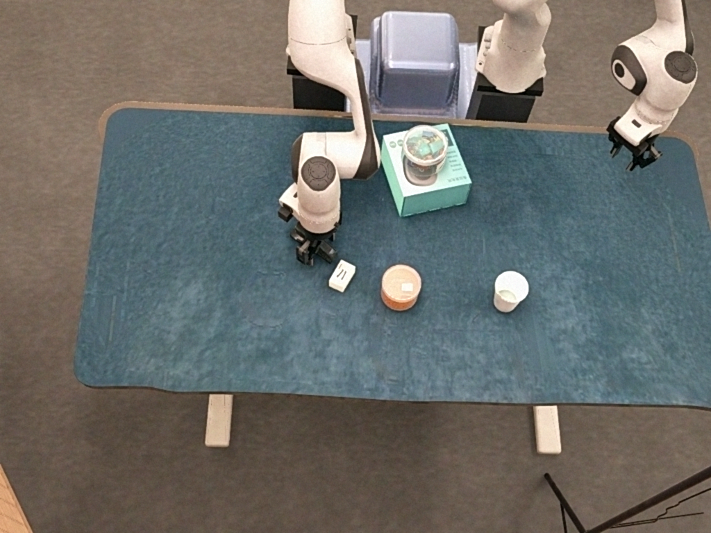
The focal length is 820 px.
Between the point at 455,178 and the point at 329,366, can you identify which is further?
the point at 455,178

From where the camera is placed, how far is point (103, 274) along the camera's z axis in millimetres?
1868

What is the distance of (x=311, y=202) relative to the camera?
1.627 meters

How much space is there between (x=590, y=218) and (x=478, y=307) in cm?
37.7

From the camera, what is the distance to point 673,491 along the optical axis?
152.6 centimetres

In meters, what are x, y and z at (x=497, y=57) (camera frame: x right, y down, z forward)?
(0.359, -0.529, 2.069)

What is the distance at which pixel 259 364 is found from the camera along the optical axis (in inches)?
70.41

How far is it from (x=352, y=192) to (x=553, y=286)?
52.7 cm

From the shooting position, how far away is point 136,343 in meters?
1.797

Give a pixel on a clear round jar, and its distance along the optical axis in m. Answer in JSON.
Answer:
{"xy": [413, 168], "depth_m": 1.885}

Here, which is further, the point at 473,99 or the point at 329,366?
the point at 473,99

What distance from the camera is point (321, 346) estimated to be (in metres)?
1.812

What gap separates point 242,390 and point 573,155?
101.3 cm

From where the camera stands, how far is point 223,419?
8.075 ft

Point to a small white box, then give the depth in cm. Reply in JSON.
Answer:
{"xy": [343, 267], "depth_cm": 186.9}

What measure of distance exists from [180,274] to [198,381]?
263mm

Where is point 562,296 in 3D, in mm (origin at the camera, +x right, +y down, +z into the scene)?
(479, 70, 1891)

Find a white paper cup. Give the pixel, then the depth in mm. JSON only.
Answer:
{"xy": [518, 289], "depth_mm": 1851}

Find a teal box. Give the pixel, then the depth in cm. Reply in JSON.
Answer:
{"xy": [457, 183], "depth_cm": 190.6}

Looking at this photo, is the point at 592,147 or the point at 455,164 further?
the point at 592,147

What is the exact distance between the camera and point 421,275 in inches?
74.79
